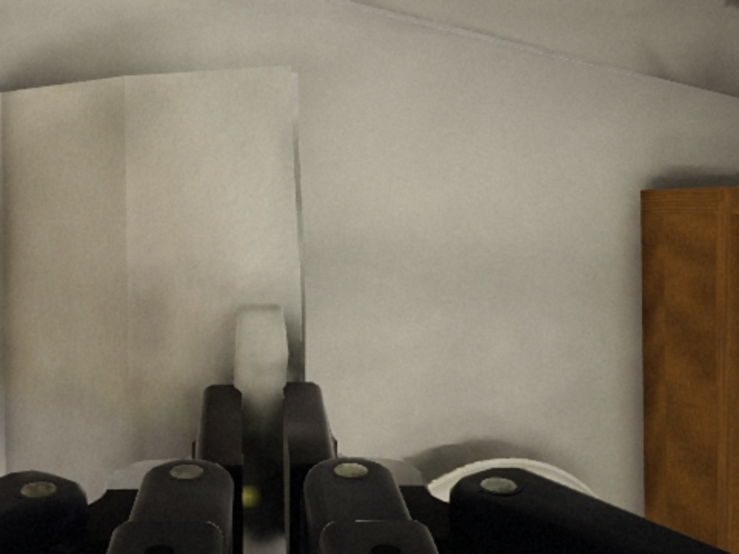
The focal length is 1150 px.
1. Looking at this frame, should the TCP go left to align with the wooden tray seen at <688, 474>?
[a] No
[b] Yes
a
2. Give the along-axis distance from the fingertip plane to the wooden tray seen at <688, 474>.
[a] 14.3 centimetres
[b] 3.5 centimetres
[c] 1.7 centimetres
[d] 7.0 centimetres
a
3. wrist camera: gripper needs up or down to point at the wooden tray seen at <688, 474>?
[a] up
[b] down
b
